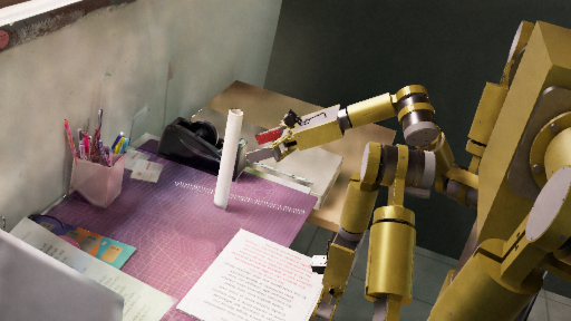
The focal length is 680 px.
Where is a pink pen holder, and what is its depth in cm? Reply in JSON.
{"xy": [93, 184], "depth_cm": 135.6}
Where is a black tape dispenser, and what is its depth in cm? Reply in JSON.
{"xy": [200, 139], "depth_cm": 159.6}
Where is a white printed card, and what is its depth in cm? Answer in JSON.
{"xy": [136, 155], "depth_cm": 160.2}
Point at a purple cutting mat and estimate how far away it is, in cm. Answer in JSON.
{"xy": [185, 225], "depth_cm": 139.3}
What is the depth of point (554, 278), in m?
2.858
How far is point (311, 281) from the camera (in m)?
1.320
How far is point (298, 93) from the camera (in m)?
2.846
